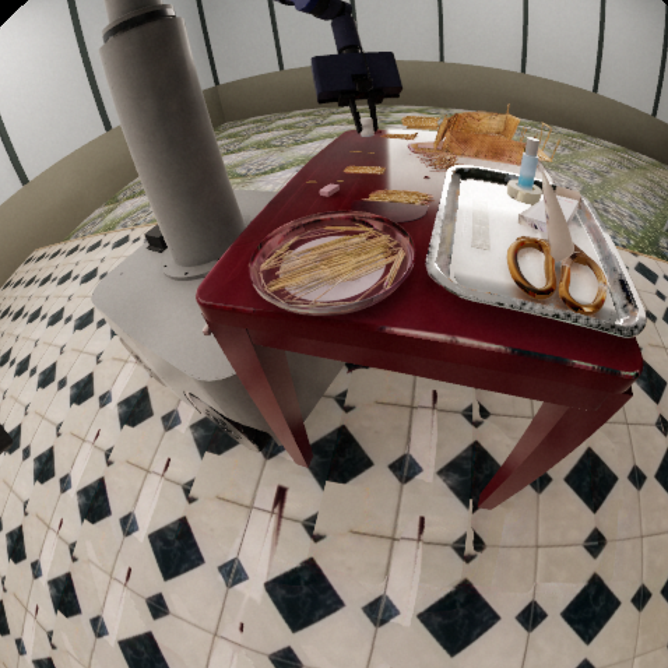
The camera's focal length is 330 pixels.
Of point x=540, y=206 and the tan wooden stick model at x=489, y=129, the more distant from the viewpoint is the tan wooden stick model at x=489, y=129.
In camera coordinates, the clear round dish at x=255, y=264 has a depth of 12 in.
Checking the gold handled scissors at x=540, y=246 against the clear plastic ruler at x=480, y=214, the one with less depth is the gold handled scissors.
